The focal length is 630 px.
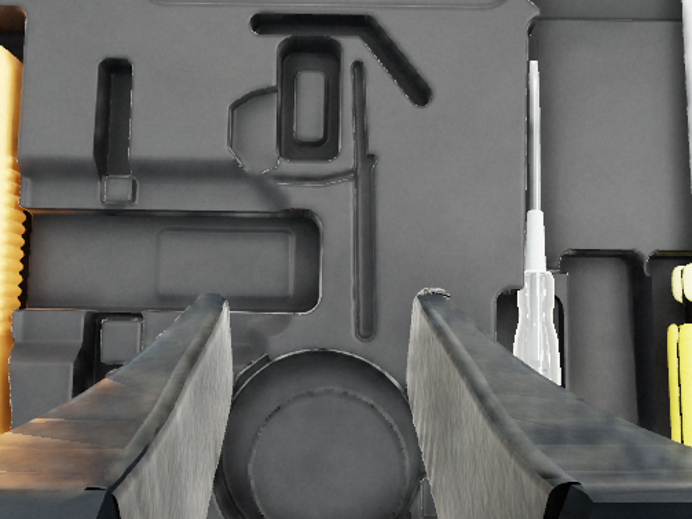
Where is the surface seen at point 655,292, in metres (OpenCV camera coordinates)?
(0.097, 0.010, 0.201)

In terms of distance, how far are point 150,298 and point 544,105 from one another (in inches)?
5.26

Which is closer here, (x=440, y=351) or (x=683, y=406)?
(x=440, y=351)

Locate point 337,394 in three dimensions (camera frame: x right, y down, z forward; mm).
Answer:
(-2, 39, 183)

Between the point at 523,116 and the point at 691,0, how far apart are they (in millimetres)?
70

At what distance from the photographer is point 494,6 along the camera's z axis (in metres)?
0.185

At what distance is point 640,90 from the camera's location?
20.0cm

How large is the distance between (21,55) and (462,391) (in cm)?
17.9

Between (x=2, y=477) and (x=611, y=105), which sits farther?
(x=611, y=105)

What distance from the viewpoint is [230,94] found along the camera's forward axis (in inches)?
7.06

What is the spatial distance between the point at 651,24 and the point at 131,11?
15.9cm

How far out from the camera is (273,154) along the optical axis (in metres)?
0.181

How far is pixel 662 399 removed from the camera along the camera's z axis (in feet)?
0.642

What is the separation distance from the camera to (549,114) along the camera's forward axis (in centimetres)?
19.9

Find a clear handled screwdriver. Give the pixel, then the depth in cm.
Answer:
[539, 329], 17.5 cm

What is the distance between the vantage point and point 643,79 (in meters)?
0.201

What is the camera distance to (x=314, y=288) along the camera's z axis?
0.186 metres

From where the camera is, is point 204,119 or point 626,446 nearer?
point 626,446
